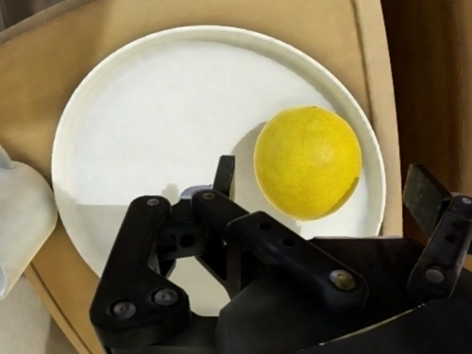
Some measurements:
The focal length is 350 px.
Determine if the end effector, advanced 90 millimetres along its pointing direction, would still be short of point (318, 234). True or false? Answer: False
What is the depth gap between the gripper fingertips and the yellow lemon at (306, 174), along the approach direction only (millimetres)? Answer: 6 millimetres
Gripper aimed at point (318, 234), within 50 millimetres? True or false? Answer: False
What's the left-right separation from the fingertips to the yellow lemon at (306, 174) (millimetres)? Answer: Left by 6 millimetres
